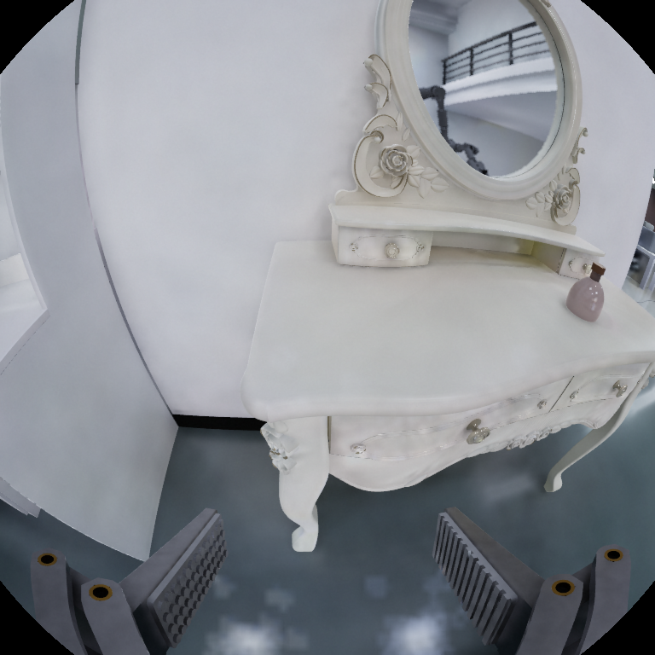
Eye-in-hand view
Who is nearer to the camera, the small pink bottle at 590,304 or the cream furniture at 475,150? The small pink bottle.
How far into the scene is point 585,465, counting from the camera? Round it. 79 cm.
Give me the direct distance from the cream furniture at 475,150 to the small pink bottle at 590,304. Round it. 41 cm.
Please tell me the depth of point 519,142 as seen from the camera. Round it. 47 cm.
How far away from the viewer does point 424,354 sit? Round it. 31 cm.
